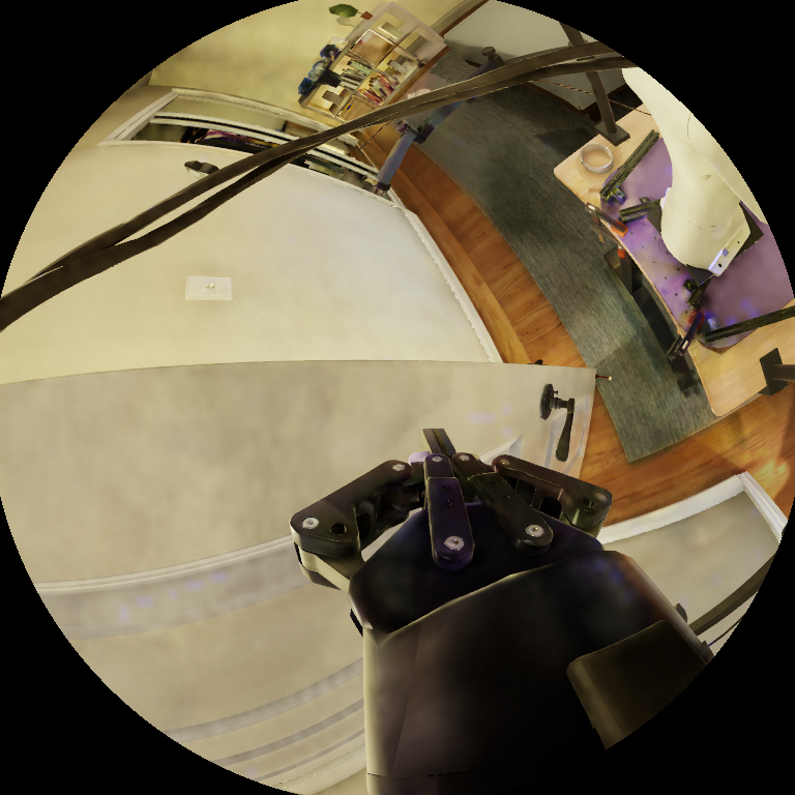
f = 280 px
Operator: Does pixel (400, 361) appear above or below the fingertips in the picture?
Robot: above
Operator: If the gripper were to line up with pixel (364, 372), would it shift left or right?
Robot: left
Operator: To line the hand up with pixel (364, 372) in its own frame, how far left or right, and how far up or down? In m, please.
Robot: 0.040m to the left; 0.043m up
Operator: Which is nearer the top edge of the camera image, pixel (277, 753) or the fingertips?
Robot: the fingertips
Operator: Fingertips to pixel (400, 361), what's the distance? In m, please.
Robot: about 0.060m
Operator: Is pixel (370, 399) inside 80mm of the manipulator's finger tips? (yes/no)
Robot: yes
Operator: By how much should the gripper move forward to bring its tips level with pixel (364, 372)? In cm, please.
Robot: about 1.4cm
